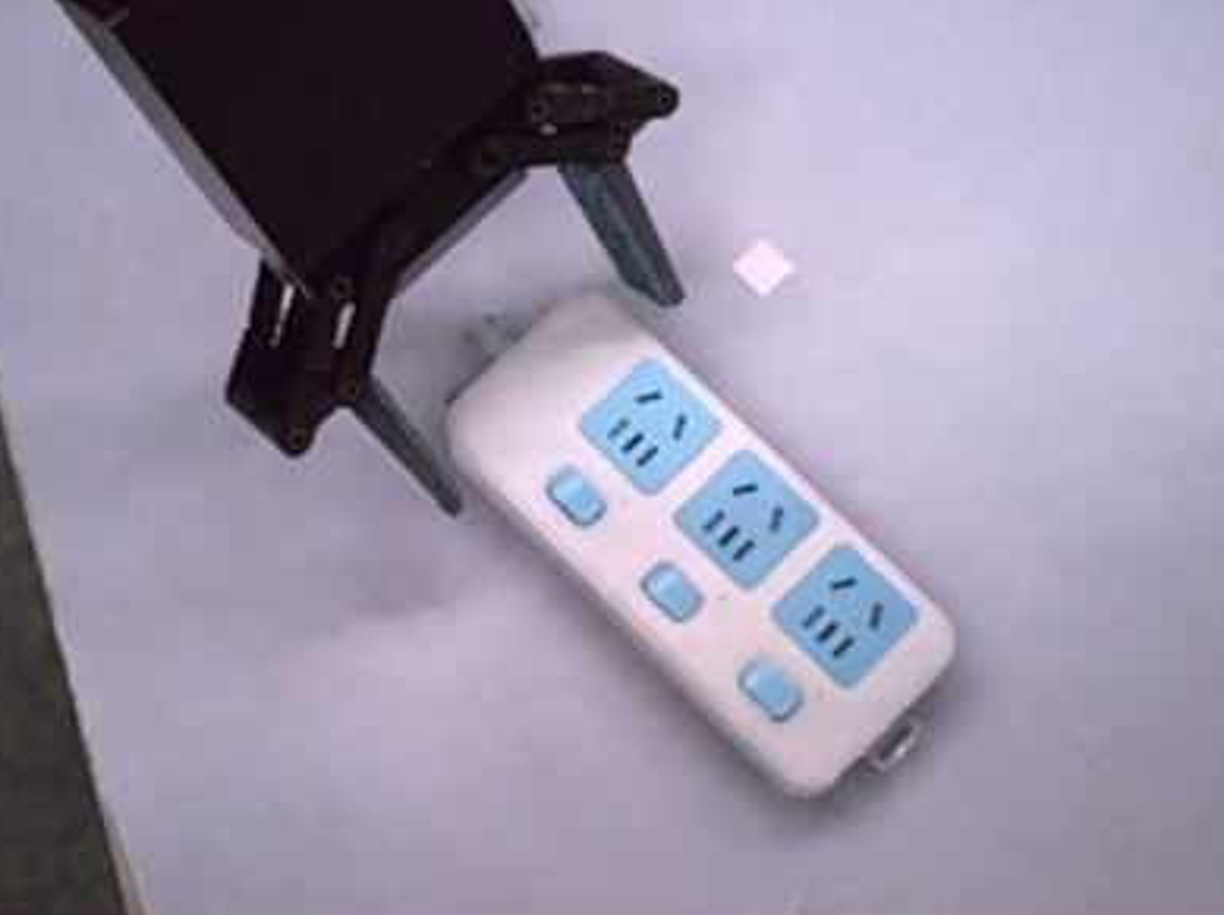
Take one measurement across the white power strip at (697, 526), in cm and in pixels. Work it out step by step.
True size ~ 7.3 cm
Edges: (607, 617), (773, 451)
Size in the image = sqrt((773 - 607)**2 + (617 - 451)**2) = 235 px
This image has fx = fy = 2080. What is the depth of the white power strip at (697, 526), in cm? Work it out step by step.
Distance from the camera = focal length * true size / size in the image = 2080 * 7.3 / 235 = 64.6 cm
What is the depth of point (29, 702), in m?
1.308
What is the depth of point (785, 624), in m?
0.631
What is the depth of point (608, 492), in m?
0.646
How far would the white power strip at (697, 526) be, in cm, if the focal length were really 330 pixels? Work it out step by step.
Distance from the camera = focal length * true size / size in the image = 330 * 7.3 / 235 = 10.3 cm
